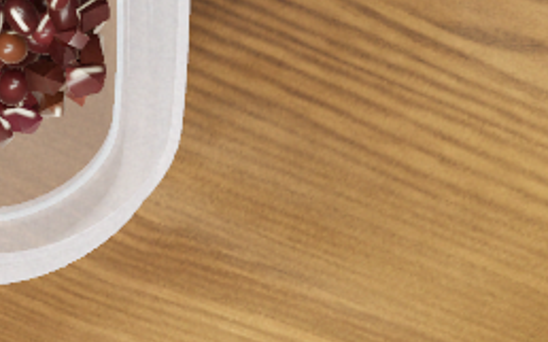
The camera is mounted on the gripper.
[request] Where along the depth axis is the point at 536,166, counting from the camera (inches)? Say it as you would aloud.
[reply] Twelve inches
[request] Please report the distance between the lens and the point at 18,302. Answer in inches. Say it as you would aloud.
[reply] Fourteen inches
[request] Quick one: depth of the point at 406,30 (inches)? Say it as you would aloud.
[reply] Twelve inches
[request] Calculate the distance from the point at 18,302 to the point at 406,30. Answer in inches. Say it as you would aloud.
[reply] Five inches
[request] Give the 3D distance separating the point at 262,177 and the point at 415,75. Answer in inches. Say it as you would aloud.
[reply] Two inches
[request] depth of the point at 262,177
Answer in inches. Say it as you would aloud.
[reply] Thirteen inches
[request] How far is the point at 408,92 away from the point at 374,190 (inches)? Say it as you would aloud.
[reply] One inch
